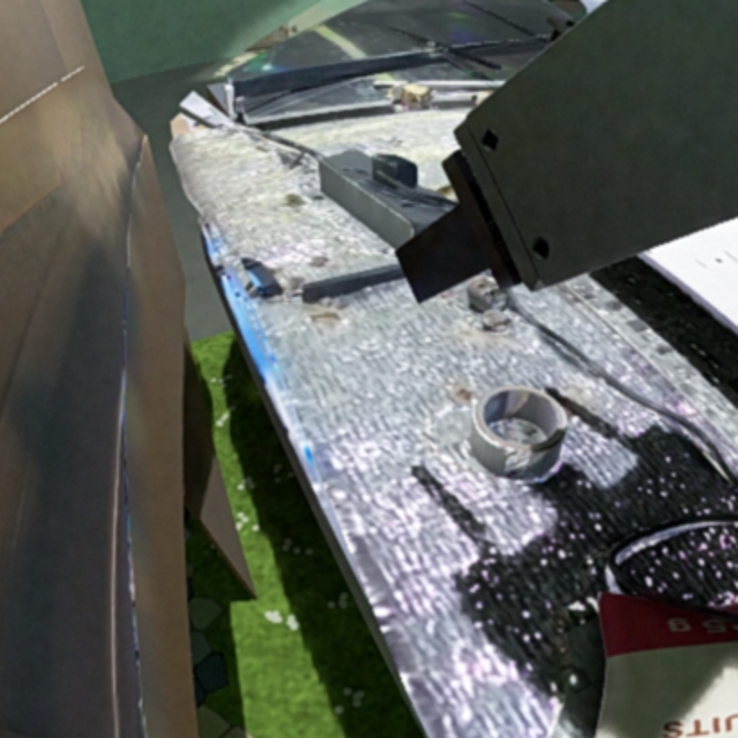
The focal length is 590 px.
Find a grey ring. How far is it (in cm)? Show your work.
Location: (513, 454)
Endpoints: (471, 424), (563, 440)
Apparent span = √((563 − 471)² + (440 − 424)²) = 93 px
Physical span ≈ 4.5 cm
Depth = focal length × physical span / apparent span = 590 × 4.5 / 93 = 28.5 cm
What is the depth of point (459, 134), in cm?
12.4
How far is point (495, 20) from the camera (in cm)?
92.8
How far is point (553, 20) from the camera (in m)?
0.148
